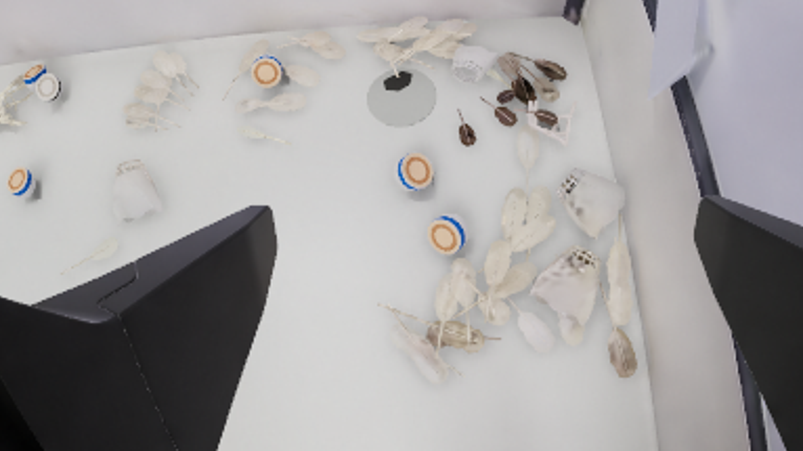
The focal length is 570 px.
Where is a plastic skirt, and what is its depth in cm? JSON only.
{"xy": [579, 277], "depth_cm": 37.2}
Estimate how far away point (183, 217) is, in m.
0.409
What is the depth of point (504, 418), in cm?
34.5
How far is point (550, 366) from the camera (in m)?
0.363
